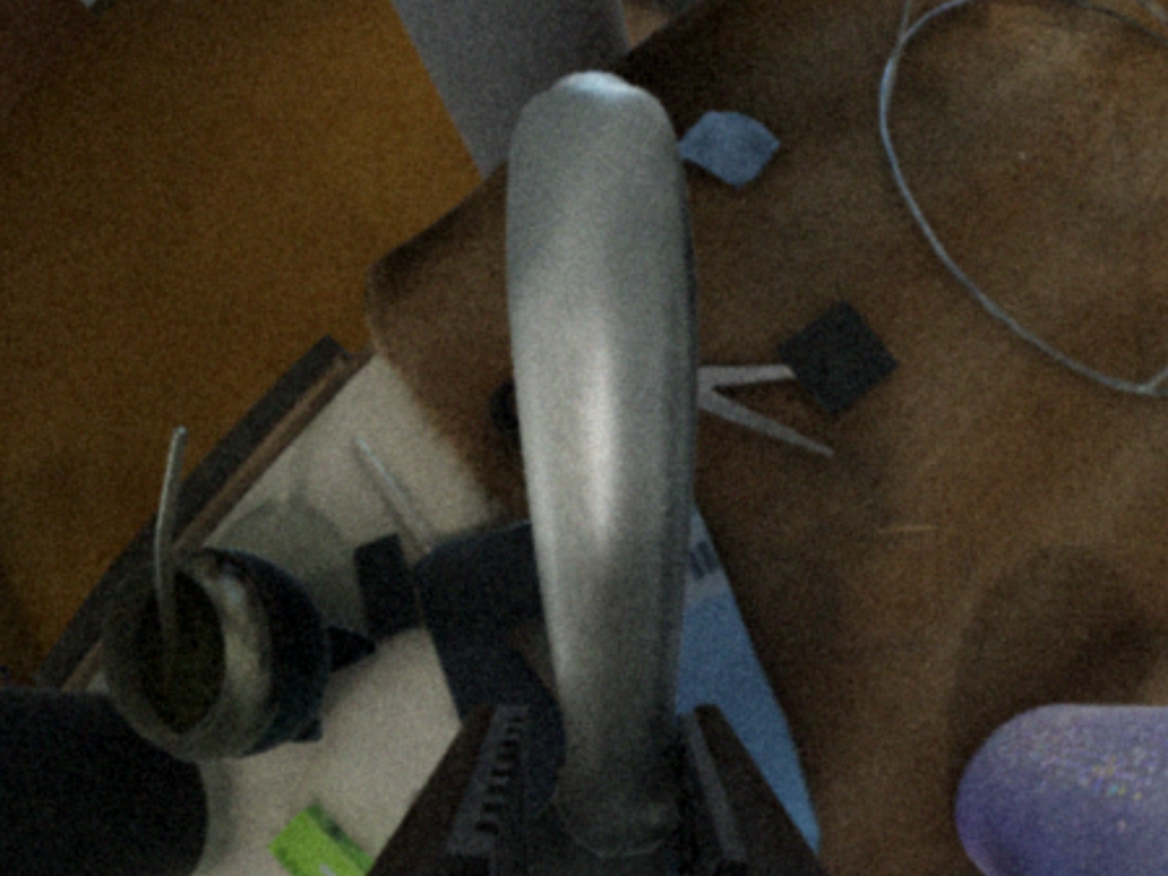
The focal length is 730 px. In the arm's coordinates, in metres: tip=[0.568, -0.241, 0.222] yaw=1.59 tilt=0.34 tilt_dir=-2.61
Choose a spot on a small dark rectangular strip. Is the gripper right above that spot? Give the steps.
Small dark rectangular strip: pixel (392, 598)
Where the gripper would land: (682, 690)
Error right in the image ≈ -0.145 m
Error up in the image ≈ 0.043 m
Image right, in the arm's axes = (cos(yaw), sin(yaw)) = (cos(1.59), sin(1.59)) = (-0.019, 1.000)
Image up, in the arm's axes = (-sin(yaw), cos(yaw)) = (-1.000, -0.019)
Move = error right × image right + error up × image up = -0.145 × (-0.019, 1.000) + 0.043 × (-1.000, -0.019) = (-0.040, -0.146) m
New position = tip + move = (0.568, -0.241) + (-0.040, -0.146) = (0.528, -0.387) m
Length of the move = √((-0.040)² + (-0.146)²) = 0.151 m
Lined up (within 0.02 m)? 0.151 ≥ 0.02, so no
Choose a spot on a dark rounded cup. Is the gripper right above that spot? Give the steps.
Dark rounded cup: pixel (238, 697)
Where the gripper would land: (682, 690)
Error right in the image ≈ -0.159 m
Error up in the image ≈ -0.006 m
Image right, in the arm's axes = (cos(yaw), sin(yaw)) = (cos(1.59), sin(1.59)) = (-0.019, 1.000)
Image up, in the arm's axes = (-sin(yaw), cos(yaw)) = (-1.000, -0.019)
Move = error right × image right + error up × image up = -0.159 × (-0.019, 1.000) + (-0.006) × (-1.000, -0.019) = (0.009, -0.159) m
New position = tip + move = (0.568, -0.241) + (0.009, -0.159) = (0.577, -0.400) m
Length of the move = √(0.009² + (-0.159)²) = 0.159 m
Lined up (within 0.02 m)? 0.159 ≥ 0.02, so no
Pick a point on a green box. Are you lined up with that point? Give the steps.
Green box: pixel (345, 866)
Where the gripper would land: (682, 690)
Error right in the image ≈ -0.163 m
Error up in the image ≈ -0.098 m
Image right, in the arm's axes = (cos(yaw), sin(yaw)) = (cos(1.59), sin(1.59)) = (-0.019, 1.000)
Image up, in the arm's axes = (-sin(yaw), cos(yaw)) = (-1.000, -0.019)
Move = error right × image right + error up × image up = -0.163 × (-0.019, 1.000) + (-0.098) × (-1.000, -0.019) = (0.101, -0.161) m
New position = tip + move = (0.568, -0.241) + (0.101, -0.161) = (0.669, -0.402) m
Length of the move = √(0.101² + (-0.161)²) = 0.190 m
Lined up (within 0.02 m)? 0.190 ≥ 0.02, so no
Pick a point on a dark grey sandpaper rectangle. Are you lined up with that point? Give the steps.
Dark grey sandpaper rectangle: pixel (830, 342)
Where the gripper would land: (682, 690)
Error right in the image ≈ 0.079 m
Error up in the image ≈ 0.165 m
Image right, in the arm's axes = (cos(yaw), sin(yaw)) = (cos(1.59), sin(1.59)) = (-0.019, 1.000)
Image up, in the arm's axes = (-sin(yaw), cos(yaw)) = (-1.000, -0.019)
Move = error right × image right + error up × image up = 0.079 × (-0.019, 1.000) + 0.165 × (-1.000, -0.019) = (-0.167, 0.076) m
New position = tip + move = (0.568, -0.241) + (-0.167, 0.076) = (0.401, -0.165) m
Length of the move = √((-0.167)² + 0.076²) = 0.183 m
Lined up (within 0.02 m)? 0.183 ≥ 0.02, so no
